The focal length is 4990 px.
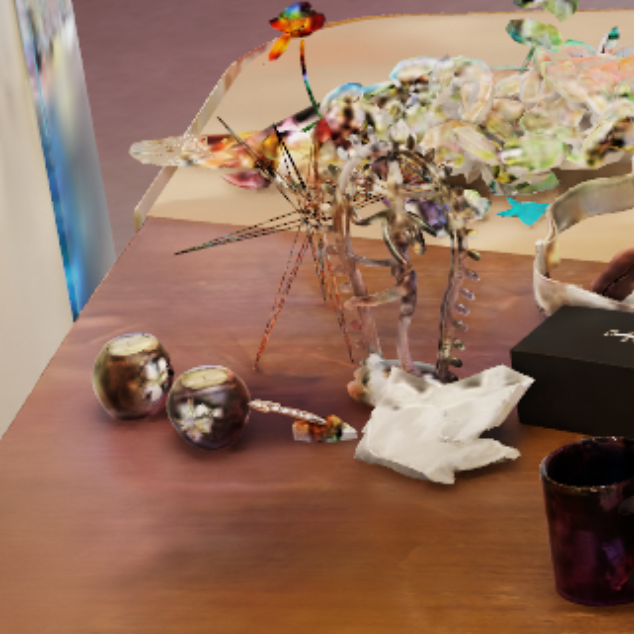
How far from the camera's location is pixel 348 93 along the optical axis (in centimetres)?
422.0

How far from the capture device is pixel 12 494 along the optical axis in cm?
381.6

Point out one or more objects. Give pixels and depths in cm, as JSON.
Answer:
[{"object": "crumpled white paper", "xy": [433, 433], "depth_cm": 375.6}, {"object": "dark mug", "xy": [607, 565], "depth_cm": 351.0}]

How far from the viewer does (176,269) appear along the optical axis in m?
4.165

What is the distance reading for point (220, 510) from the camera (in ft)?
12.289

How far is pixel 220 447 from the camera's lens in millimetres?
3833

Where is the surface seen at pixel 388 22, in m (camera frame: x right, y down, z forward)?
(0.066, -0.272, 4.615)

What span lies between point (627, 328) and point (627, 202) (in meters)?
0.218

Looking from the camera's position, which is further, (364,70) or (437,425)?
(364,70)

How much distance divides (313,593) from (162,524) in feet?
0.589

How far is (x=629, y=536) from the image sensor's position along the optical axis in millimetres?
3504

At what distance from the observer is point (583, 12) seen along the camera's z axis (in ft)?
15.012

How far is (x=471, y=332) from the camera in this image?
3.977 m

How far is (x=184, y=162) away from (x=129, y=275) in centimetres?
22.8

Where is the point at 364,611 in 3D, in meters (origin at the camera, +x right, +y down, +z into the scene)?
(0.034, 0.211, 3.569)

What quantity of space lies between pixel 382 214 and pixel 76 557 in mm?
363
